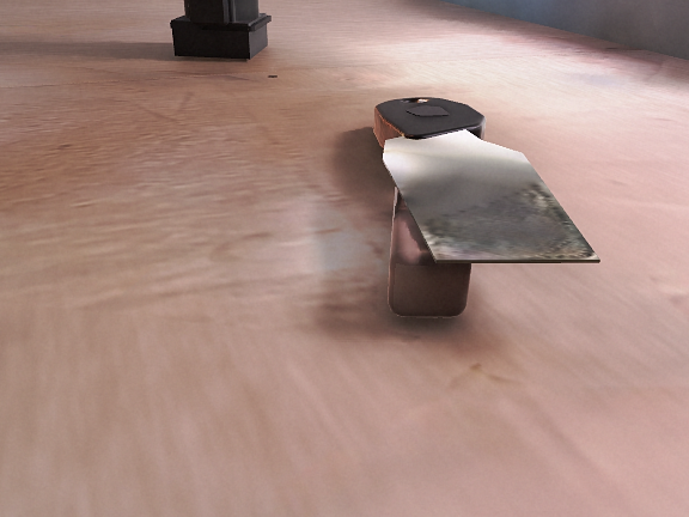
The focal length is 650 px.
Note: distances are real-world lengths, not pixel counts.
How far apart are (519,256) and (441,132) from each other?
0.103 meters

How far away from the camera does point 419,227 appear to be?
186mm

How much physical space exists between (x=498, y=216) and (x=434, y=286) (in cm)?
3.4

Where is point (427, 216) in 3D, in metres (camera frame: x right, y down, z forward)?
(0.025, -0.013, 0.193)

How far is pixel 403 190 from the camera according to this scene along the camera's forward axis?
0.209 meters

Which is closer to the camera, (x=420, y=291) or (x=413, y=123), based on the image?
(x=420, y=291)

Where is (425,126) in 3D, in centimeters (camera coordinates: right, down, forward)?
(3.4, -5.5, 27.1)

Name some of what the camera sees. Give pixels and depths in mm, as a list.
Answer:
- putty knife [479, 199]: 204 mm

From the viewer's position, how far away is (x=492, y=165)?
23.0 cm

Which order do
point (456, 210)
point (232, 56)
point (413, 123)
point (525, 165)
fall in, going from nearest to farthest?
1. point (456, 210)
2. point (525, 165)
3. point (413, 123)
4. point (232, 56)

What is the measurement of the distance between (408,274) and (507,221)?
0.037m

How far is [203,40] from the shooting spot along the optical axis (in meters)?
0.495

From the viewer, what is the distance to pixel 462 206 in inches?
7.83

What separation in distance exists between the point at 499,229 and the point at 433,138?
0.082 meters

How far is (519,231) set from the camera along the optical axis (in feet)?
0.604

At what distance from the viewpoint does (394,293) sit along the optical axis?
0.587 ft

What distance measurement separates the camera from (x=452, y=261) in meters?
0.169

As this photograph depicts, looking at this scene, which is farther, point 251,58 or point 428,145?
point 251,58
